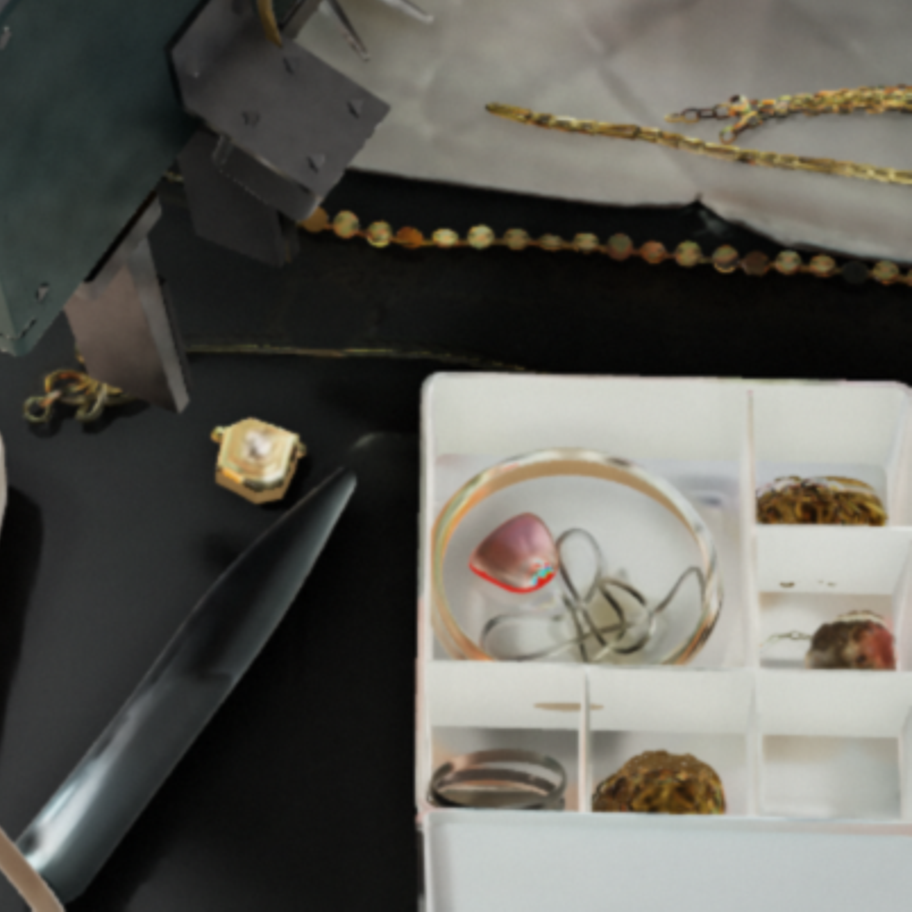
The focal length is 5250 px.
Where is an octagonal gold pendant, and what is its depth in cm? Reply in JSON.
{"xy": [250, 475], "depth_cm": 119.5}
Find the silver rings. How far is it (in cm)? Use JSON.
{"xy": [502, 795], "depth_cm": 114.8}
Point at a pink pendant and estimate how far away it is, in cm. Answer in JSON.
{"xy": [532, 554], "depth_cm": 118.0}
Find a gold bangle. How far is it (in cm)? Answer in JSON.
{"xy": [457, 647], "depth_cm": 116.1}
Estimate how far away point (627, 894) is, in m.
1.077
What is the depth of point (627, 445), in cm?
119.7
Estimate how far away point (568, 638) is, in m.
1.175
